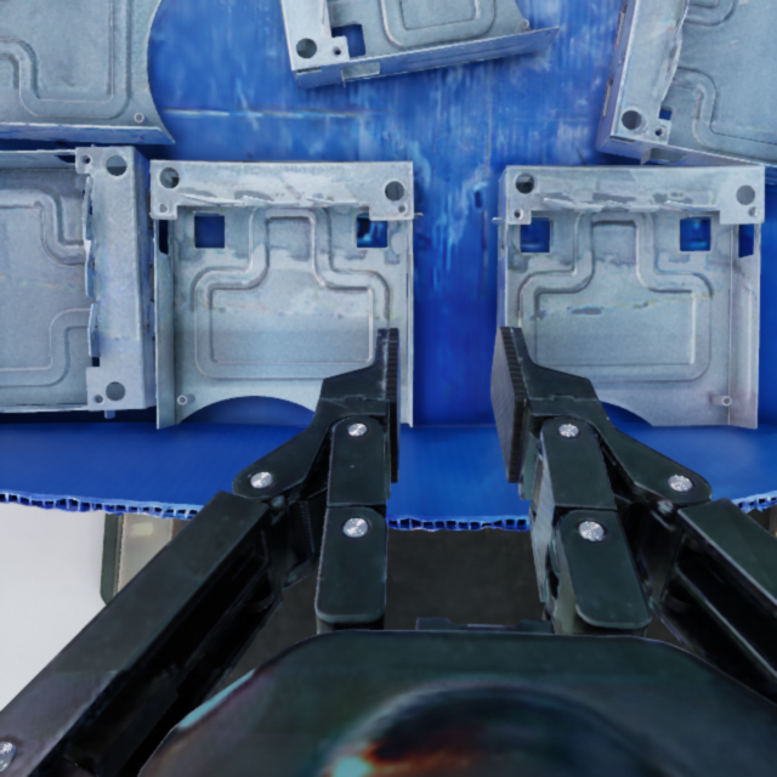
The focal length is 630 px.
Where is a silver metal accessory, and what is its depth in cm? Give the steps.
Position in the image: (637, 349)
Edges: (497, 288), (759, 297)
Size in the image = sqrt((759 - 497)^2 + (297 - 288)^2) = 262 px
Real size ≈ 11.5 cm
Distance = focal length * real size / size in the image = 630 * 11.5 / 262 = 27.7 cm
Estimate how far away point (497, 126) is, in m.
0.288
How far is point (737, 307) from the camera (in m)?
0.285
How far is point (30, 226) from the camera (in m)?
0.285
